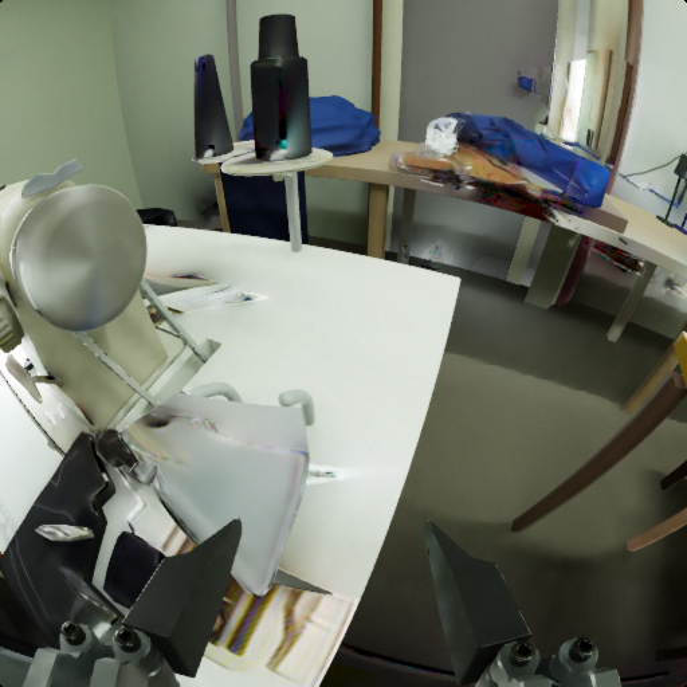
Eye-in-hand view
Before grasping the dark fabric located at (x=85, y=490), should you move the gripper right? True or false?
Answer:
false
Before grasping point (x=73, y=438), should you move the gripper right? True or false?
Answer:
false
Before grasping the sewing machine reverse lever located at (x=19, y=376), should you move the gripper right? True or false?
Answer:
false
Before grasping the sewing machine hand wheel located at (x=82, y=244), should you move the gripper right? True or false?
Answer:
false
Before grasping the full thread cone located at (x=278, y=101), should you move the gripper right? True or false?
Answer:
false
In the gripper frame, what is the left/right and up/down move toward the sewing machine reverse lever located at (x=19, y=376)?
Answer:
left 26.0 cm, up 2.9 cm
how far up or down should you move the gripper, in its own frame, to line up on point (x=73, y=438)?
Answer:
down 3.8 cm
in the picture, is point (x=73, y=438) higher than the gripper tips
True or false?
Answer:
true
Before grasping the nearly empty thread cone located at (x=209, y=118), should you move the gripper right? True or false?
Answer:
false
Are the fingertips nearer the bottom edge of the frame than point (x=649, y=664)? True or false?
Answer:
false
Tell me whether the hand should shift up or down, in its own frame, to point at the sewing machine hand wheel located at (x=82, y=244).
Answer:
up
